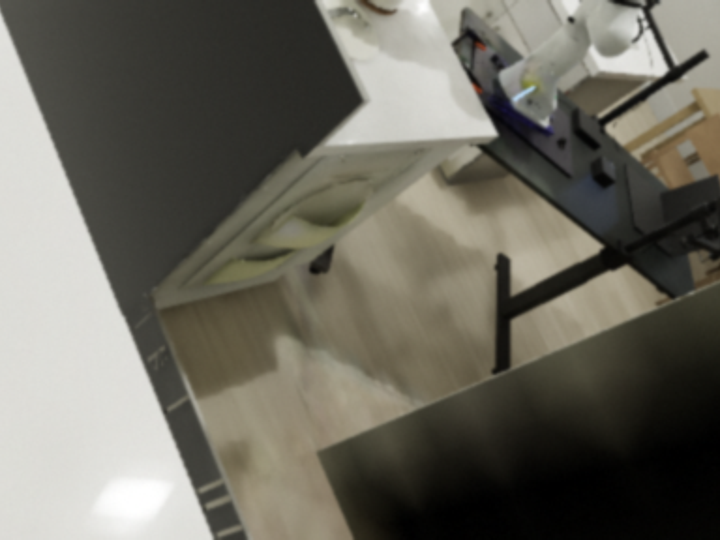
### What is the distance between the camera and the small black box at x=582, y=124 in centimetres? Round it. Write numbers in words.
Two hundred twenty-six centimetres

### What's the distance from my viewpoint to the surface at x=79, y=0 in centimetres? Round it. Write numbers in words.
One hundred seventy-five centimetres

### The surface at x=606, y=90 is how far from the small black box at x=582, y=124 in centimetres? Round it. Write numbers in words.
Sixty-nine centimetres

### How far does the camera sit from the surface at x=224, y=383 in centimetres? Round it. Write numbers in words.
Two hundred two centimetres

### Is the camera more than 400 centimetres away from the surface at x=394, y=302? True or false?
False

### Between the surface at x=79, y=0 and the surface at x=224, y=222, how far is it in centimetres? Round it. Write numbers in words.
Seventy-six centimetres

